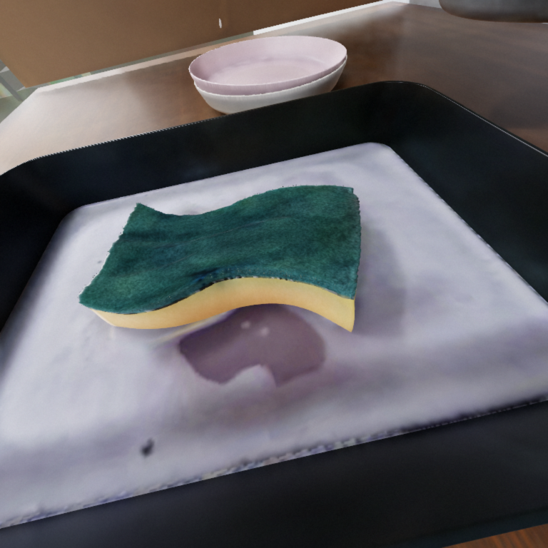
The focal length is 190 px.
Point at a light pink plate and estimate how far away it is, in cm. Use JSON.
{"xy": [230, 75], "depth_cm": 26.4}
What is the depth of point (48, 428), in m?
0.08
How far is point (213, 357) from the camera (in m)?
0.08
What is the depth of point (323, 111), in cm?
13.2
